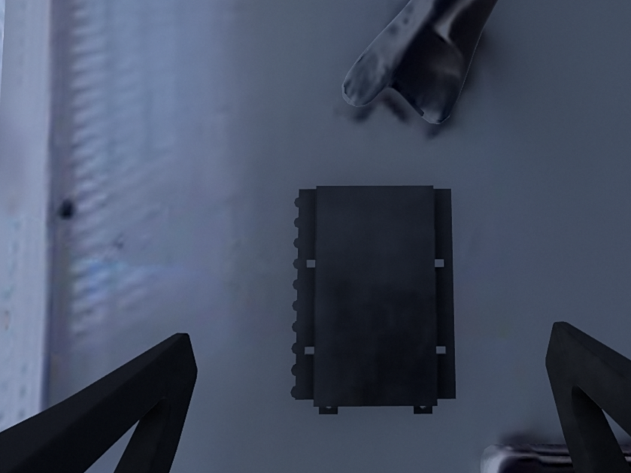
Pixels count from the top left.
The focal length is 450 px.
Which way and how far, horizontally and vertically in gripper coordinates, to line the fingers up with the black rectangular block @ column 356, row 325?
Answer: 0.7 centimeters left, 4.4 centimeters down
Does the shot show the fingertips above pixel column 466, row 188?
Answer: no
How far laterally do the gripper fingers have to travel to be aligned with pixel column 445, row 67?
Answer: 3.1 centimeters right
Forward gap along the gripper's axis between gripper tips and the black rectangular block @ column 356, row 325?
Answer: 5.8 centimeters
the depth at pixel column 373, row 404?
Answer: 17.9 centimeters
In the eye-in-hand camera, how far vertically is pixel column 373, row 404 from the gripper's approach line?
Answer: 7.0 centimeters down
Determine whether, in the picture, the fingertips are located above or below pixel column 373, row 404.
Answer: above
